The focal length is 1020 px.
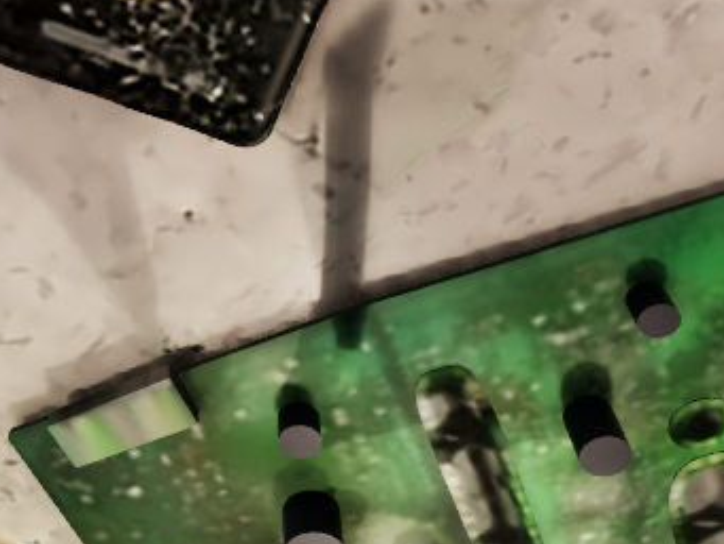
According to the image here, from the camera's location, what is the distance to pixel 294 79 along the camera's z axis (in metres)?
0.163

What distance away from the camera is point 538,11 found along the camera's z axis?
0.160m

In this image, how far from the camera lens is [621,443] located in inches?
7.51

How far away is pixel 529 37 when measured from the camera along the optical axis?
0.533ft

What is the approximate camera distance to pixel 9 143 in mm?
164

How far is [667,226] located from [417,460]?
6.6 cm

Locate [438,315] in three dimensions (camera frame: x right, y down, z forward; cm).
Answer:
(1.3, 0.8, 18.6)

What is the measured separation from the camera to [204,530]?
209 mm

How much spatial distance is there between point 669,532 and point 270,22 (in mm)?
139

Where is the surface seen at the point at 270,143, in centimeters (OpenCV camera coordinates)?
(-1.5, -2.1, 16.8)

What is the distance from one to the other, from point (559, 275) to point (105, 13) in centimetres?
8.9

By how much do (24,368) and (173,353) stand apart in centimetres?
2.9

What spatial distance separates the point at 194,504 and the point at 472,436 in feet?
0.190

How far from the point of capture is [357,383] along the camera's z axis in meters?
0.192

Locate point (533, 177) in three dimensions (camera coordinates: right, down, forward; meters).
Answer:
(0.029, -0.016, 0.176)

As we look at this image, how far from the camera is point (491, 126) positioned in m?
0.170

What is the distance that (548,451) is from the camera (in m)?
0.206
